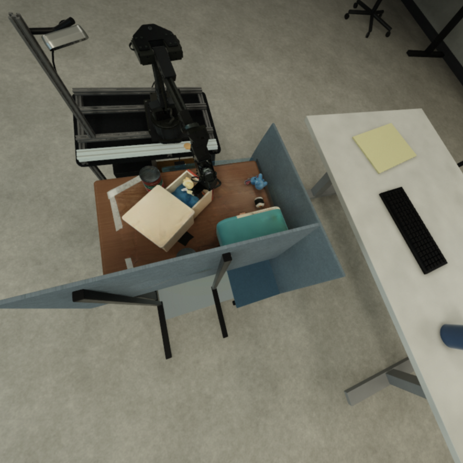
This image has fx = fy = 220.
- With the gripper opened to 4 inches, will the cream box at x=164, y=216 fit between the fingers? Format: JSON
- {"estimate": false}
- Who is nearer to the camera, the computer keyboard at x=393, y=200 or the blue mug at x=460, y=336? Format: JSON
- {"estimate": "blue mug"}
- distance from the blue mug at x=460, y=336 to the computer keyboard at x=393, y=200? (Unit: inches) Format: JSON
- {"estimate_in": 20.4}
